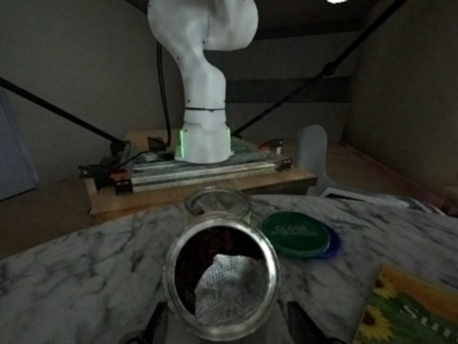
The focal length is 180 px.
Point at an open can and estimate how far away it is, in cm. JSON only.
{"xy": [221, 296], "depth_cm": 14.2}
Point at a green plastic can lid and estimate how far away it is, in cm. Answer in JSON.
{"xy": [294, 233], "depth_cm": 25.3}
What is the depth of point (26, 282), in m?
0.20
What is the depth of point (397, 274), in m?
0.19
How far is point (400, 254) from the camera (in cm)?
23.2
